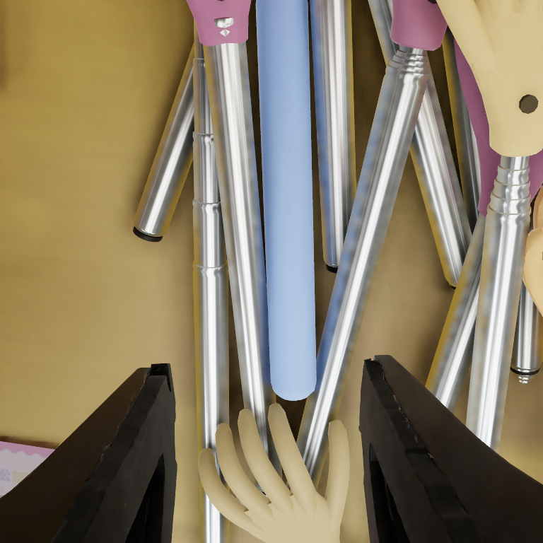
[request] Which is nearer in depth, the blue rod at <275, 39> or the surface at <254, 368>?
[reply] The blue rod at <275, 39>
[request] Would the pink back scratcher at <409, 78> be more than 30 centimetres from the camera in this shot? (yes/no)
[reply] No
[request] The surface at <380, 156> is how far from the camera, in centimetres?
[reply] About 14.6 centimetres
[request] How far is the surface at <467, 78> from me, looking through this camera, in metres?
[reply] About 0.144 metres
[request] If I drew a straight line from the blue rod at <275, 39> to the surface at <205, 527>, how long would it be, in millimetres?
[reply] About 148 millimetres
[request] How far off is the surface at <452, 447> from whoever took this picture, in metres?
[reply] About 0.068 metres
